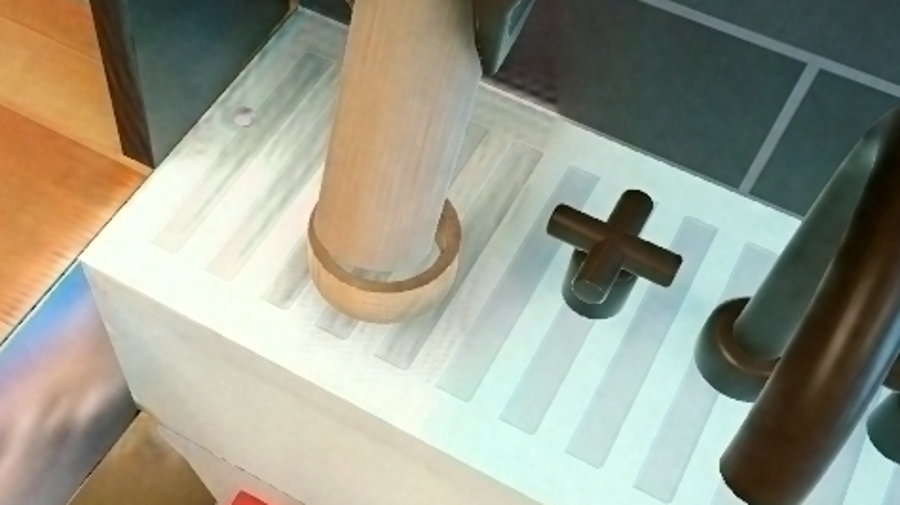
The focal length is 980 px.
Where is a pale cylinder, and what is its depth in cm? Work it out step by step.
Position in the image: (397, 126)
Edge pixels: (338, 94), (468, 118)
Apparent size = sqrt((468 - 338)**2 + (118 - 94)**2) = 132 px
Actual size ~ 2.8 cm
Distance from the camera = focal length * actual size / apparent size = 980 * 2.8 / 132 = 20.8 cm
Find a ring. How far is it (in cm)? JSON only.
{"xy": [342, 283], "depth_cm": 25.0}
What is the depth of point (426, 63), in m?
0.192
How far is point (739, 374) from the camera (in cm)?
24.2
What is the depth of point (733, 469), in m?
0.153
